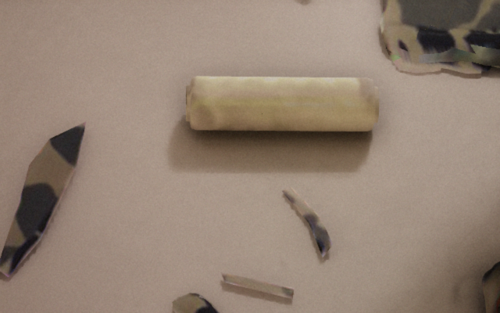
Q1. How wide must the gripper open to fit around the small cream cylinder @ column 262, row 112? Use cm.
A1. Around 1.6 cm.

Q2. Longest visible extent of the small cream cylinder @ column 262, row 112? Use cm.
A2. Around 5.8 cm.

